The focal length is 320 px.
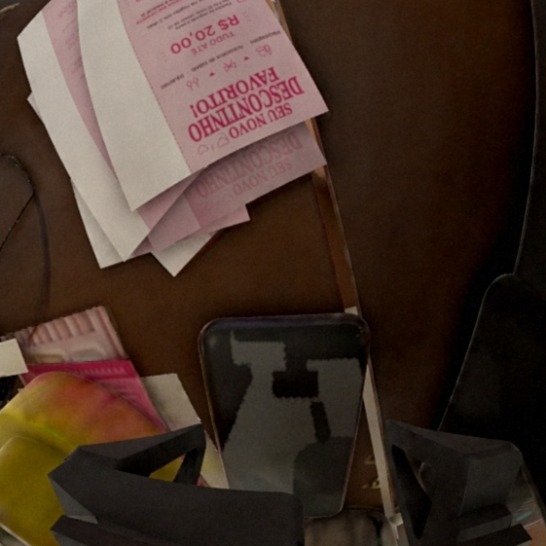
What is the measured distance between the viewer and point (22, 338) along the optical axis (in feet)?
0.523

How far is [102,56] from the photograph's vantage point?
101 millimetres

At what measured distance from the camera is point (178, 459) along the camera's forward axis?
166 mm

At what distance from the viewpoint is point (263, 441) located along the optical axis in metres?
0.154

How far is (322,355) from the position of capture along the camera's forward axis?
0.136 m

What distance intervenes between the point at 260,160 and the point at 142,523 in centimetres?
12.1

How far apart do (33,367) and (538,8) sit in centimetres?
34.2

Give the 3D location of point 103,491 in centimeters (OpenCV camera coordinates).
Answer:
(-4.5, 5.6, 6.2)

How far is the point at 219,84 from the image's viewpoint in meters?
0.105

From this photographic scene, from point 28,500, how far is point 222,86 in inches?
7.52

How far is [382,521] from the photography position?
17.2cm

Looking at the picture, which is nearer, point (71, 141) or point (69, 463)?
point (69, 463)

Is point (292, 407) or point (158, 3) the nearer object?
point (158, 3)

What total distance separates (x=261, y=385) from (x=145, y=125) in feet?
0.405

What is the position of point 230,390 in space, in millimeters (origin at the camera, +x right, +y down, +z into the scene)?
(-21, 56, 146)

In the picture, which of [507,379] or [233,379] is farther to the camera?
[233,379]

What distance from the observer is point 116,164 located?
0.114m
